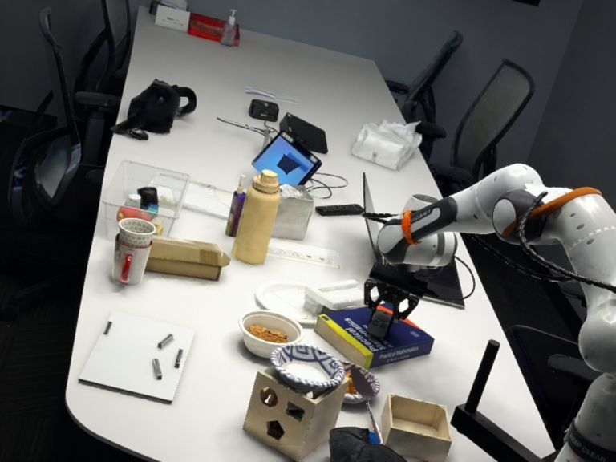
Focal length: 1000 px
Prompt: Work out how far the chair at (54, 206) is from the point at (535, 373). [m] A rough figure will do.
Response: Approximately 1.7 m

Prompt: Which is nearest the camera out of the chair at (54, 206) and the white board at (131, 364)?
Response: The white board

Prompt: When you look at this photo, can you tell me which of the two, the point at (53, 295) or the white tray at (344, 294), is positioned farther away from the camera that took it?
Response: The point at (53, 295)

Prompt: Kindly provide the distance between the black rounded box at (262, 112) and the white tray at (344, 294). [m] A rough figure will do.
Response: Approximately 1.4 m

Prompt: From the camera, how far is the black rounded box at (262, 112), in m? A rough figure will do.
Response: Approximately 3.9 m

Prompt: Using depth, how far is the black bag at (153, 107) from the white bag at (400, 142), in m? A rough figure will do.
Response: Approximately 0.9 m

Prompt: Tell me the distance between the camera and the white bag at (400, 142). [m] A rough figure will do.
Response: Approximately 3.8 m

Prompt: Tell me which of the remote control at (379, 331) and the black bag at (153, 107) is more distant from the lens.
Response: The black bag

